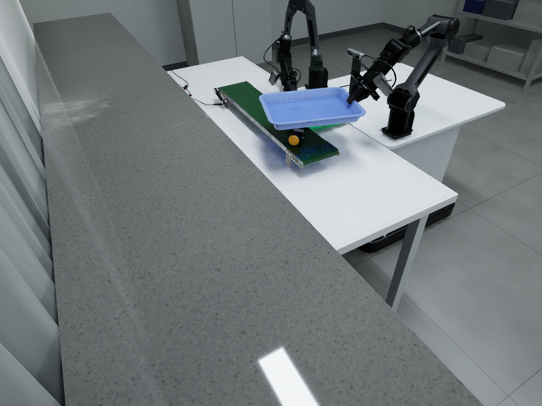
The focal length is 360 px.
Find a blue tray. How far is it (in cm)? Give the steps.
Location: (329, 102)
Edge pixels: (264, 112), (358, 103)
Size in pixels = √((358 − 264)² + (112 − 103)²) = 94 px
Real size ≈ 32.0 cm
Depth = focal length × real size ÷ size in pixels = 360 × 32.0 ÷ 94 = 122.6 cm
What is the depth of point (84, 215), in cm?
96.9
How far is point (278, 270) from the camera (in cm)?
80.0
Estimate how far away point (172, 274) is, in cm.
80.3
